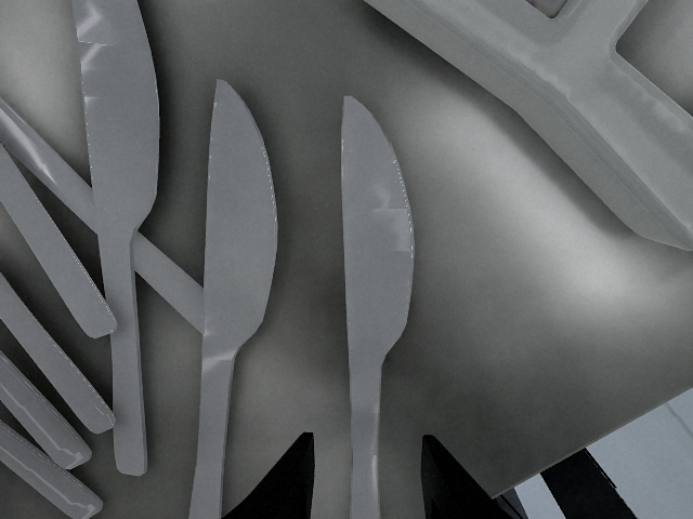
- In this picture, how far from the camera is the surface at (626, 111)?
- 7 centimetres
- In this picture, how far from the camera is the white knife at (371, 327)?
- 10 centimetres
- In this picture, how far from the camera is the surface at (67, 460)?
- 12 centimetres
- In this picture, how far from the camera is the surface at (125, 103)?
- 9 centimetres
